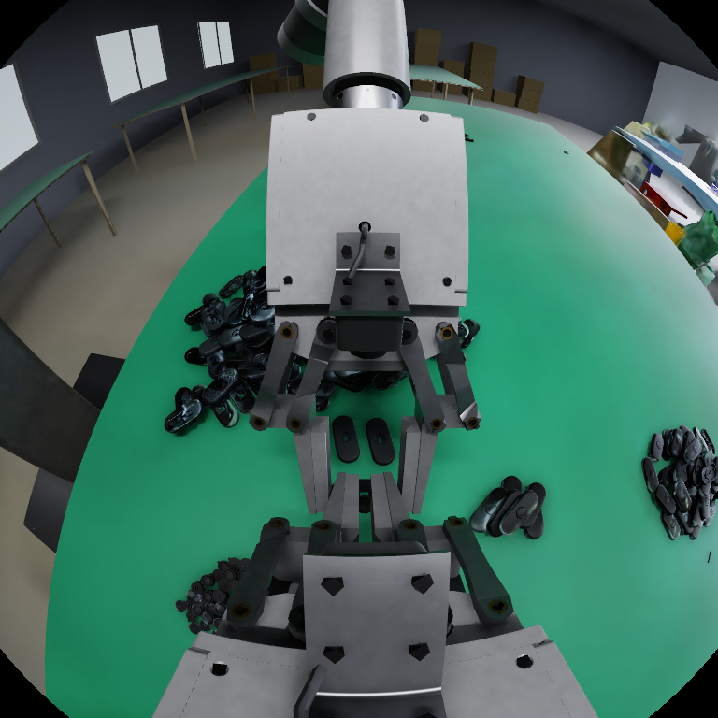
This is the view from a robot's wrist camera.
Prompt: what's the real distance the spot at [451, 683] to the black oval cover at [343, 448]
Options: 0.494 m | 0.230 m
Response: 0.230 m

Prompt: Which has the larger depth value, the black oval cover at [343, 448] or the spot at [423, 308]?
Options: the black oval cover at [343, 448] | the spot at [423, 308]
Response: the black oval cover at [343, 448]

Prompt: How far is the spot at [481, 616] from me, looking through this camera?
Options: 0.065 m | 0.109 m
Response: 0.065 m

Prompt: I'd like to know which is nearer the camera: the spot at [451, 683] or the spot at [277, 355].
Options: the spot at [277, 355] | the spot at [451, 683]
Response: the spot at [451, 683]

Prompt: How far off is the spot at [278, 122] from whoever took this picture?
Options: 0.081 m | 0.162 m | 0.115 m
Response: 0.115 m

